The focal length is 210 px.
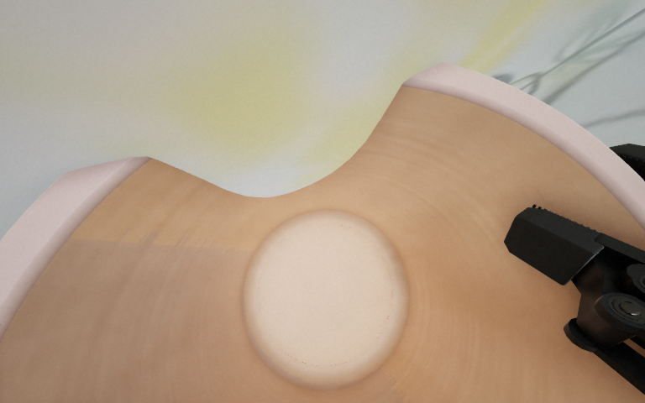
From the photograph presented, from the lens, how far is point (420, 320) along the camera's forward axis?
172mm

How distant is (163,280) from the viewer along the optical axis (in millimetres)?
84

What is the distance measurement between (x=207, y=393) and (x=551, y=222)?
166 mm

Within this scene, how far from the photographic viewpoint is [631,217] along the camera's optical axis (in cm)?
6.2

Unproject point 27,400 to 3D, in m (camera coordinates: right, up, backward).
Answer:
(-0.067, -0.045, -0.048)

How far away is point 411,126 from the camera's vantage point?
8.0 centimetres

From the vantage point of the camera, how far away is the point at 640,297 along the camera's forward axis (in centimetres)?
4.7

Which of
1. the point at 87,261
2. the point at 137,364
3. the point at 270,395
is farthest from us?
the point at 270,395

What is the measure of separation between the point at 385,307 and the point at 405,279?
3.2 cm

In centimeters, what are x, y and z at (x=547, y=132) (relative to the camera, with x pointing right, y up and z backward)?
(6.7, 2.1, -6.3)

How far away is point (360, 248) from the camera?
0.21 metres

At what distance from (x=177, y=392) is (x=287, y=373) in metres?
0.11

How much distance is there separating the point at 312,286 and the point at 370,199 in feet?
0.33

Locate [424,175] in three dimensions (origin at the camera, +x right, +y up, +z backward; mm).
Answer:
(51, 13, -106)

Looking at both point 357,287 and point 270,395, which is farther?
point 357,287

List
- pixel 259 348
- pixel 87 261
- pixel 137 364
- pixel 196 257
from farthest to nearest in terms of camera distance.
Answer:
1. pixel 259 348
2. pixel 196 257
3. pixel 137 364
4. pixel 87 261

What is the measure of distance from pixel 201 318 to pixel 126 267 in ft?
0.24

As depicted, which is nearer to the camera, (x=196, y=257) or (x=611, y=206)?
(x=611, y=206)

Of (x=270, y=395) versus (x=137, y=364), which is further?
(x=270, y=395)

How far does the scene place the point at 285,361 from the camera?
0.18 metres

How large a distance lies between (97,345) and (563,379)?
168 mm

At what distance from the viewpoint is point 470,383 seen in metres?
0.12

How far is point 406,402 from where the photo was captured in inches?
5.52
